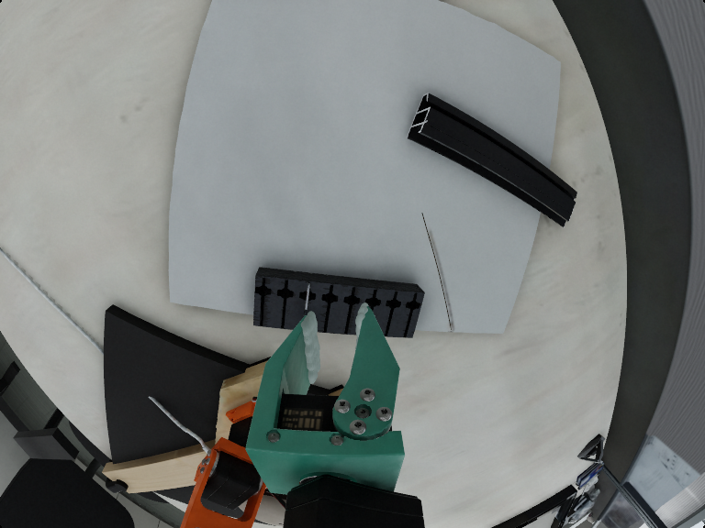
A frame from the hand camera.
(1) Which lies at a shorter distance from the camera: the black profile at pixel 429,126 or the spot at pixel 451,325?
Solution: Between the black profile at pixel 429,126 and the spot at pixel 451,325, the one closer to the camera is the black profile at pixel 429,126.
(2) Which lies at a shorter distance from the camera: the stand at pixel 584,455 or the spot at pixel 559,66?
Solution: Between the stand at pixel 584,455 and the spot at pixel 559,66, the one closer to the camera is the spot at pixel 559,66.
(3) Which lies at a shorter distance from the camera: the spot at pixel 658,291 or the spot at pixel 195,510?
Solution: Between the spot at pixel 658,291 and the spot at pixel 195,510, the one closer to the camera is the spot at pixel 195,510.
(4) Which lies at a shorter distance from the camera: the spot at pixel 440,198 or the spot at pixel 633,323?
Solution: Between the spot at pixel 440,198 and the spot at pixel 633,323, the one closer to the camera is the spot at pixel 440,198.
